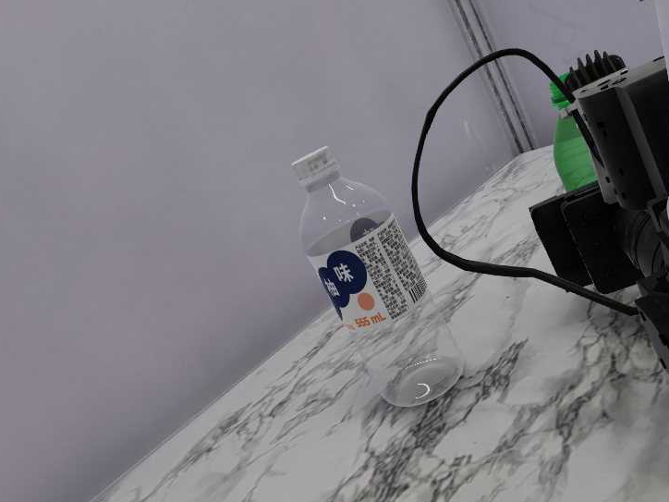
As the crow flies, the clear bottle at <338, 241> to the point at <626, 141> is 18.7 cm.
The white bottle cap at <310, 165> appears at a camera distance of 39.3 cm.
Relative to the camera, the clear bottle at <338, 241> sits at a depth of 38.6 cm.
